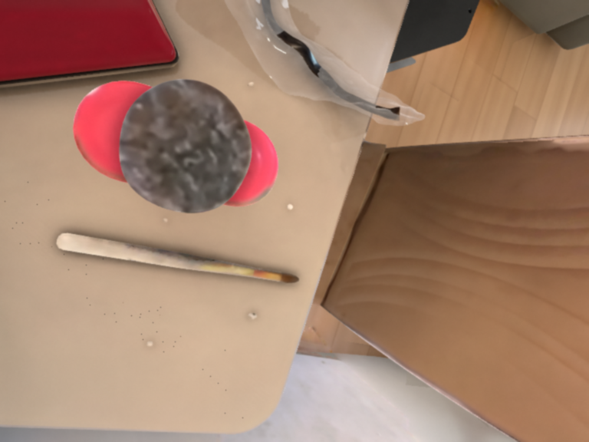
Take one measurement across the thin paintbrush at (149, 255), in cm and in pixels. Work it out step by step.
Real span ≈ 20.6 cm
Endpoints: (56, 240), (298, 280)
Span in the image = sqrt((298 - 56)^2 + (280 - 240)^2) = 245 px
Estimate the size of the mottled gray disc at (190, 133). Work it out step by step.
Real span ≈ 6.5 cm
Endpoints: (155, 204), (214, 87)
Span in the image = sqrt((214 - 155)^2 + (204 - 87)^2) = 131 px
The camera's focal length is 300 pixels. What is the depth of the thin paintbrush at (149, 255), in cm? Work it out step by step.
Depth = focal length * real span / span in the image = 300 * 20.6 / 245 = 25.2 cm
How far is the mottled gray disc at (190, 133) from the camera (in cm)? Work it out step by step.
Depth = focal length * real span / span in the image = 300 * 6.5 / 131 = 14.9 cm
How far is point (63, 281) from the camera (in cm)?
24.4
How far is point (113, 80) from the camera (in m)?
0.241
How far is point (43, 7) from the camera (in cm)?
19.4
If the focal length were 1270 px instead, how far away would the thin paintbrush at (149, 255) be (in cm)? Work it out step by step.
Depth = focal length * real span / span in the image = 1270 * 20.6 / 245 = 106.8 cm
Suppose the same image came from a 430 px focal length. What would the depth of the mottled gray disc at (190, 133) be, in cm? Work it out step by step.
Depth = focal length * real span / span in the image = 430 * 6.5 / 131 = 21.3 cm
